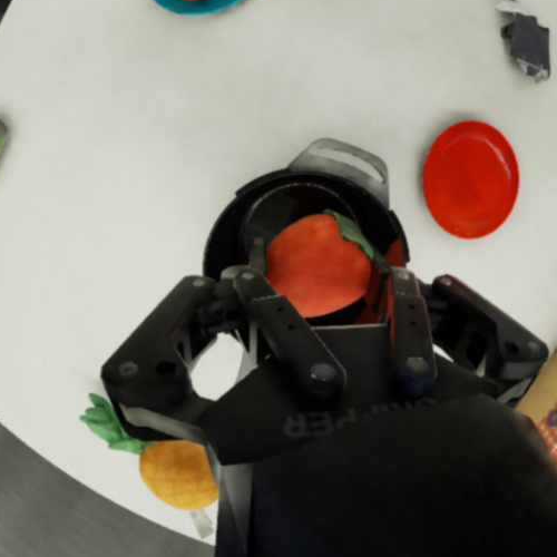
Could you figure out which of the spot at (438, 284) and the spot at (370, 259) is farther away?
spot at (370, 259)
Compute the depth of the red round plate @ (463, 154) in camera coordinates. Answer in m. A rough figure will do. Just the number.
0.22
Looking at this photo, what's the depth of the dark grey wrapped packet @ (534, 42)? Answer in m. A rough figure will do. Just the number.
0.17
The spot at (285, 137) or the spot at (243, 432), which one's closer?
spot at (243, 432)
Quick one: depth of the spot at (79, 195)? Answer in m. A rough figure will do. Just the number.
0.25
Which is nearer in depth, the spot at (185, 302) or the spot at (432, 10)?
spot at (185, 302)
